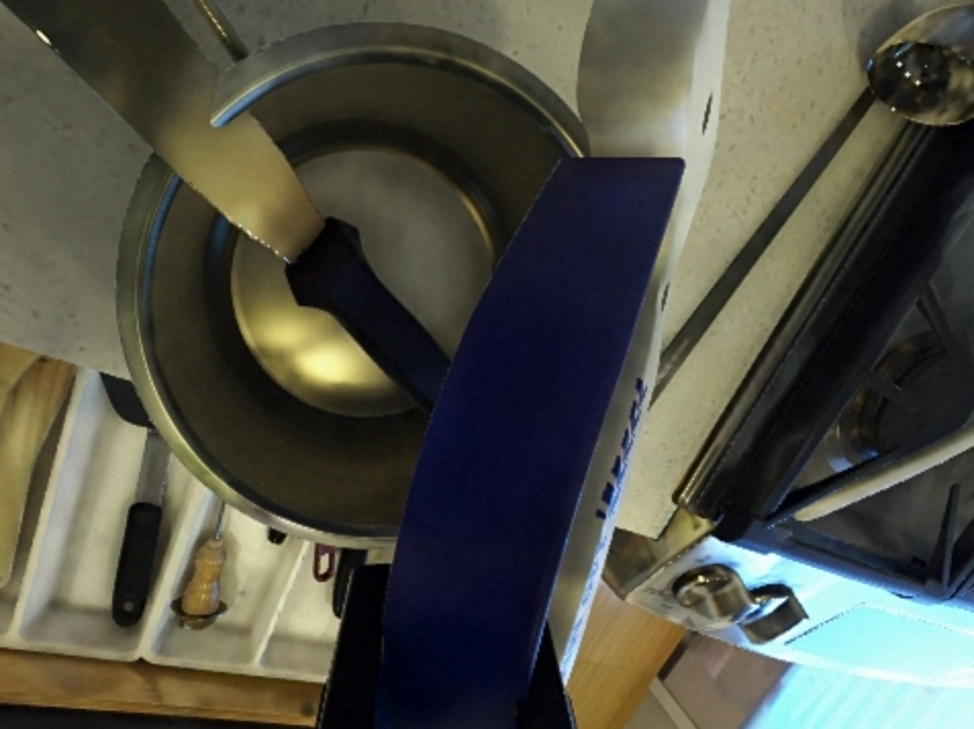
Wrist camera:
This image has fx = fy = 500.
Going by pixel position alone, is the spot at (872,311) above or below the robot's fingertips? above
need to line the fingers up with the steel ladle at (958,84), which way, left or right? right
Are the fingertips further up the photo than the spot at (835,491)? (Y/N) N
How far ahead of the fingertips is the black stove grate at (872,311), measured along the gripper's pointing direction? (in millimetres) 234 mm
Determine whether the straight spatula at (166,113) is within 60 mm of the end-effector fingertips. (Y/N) N
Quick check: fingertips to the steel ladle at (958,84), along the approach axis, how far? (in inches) 10.5 in
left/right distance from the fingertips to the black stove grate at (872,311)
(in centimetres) 25.6 cm right
